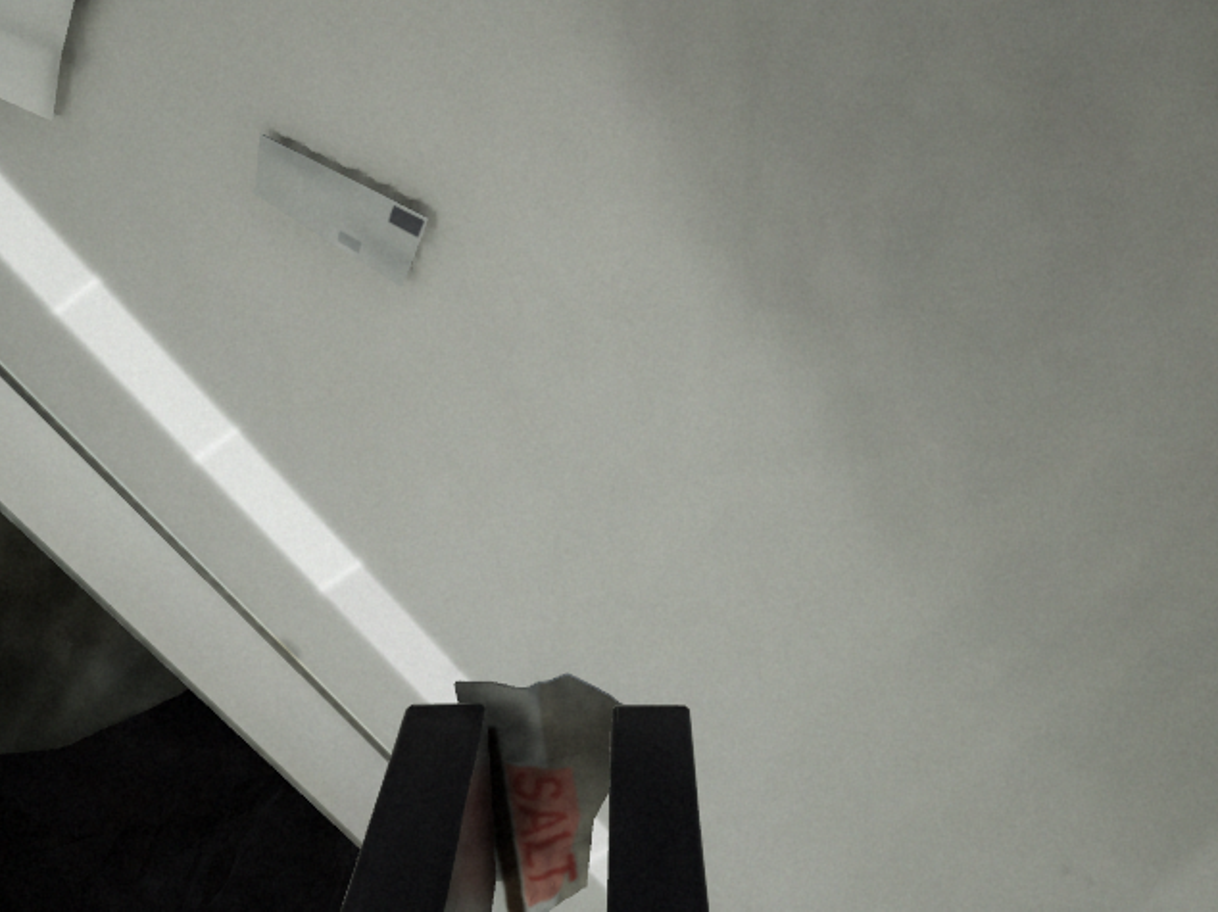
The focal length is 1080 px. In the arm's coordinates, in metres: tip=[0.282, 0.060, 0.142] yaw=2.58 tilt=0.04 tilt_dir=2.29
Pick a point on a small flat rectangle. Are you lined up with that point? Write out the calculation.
Small flat rectangle: at (329, 214)
Where the gripper would land: (558, 463)
Offset right in the picture ~ -0.031 m
Offset up in the picture ~ 0.041 m
Picture right, in the arm's axes = (cos(yaw), sin(yaw)) = (cos(2.58), sin(2.58)) = (-0.846, 0.533)
Picture up, in the arm's axes = (-sin(yaw), cos(yaw)) = (-0.533, -0.846)
Move = offset right * picture right + offset up * picture up = -0.031 * (-0.846, 0.533) + 0.041 * (-0.533, -0.846) = (0.004, -0.051) m
New position = tip + move = (0.282, 0.060) + (0.004, -0.051) = (0.286, 0.009) m
Distance to move = sqrt(0.004**2 + (-0.051)**2) = 0.051 m
Lined up (within 0.02 m)? 0.051 >= 0.02, so no
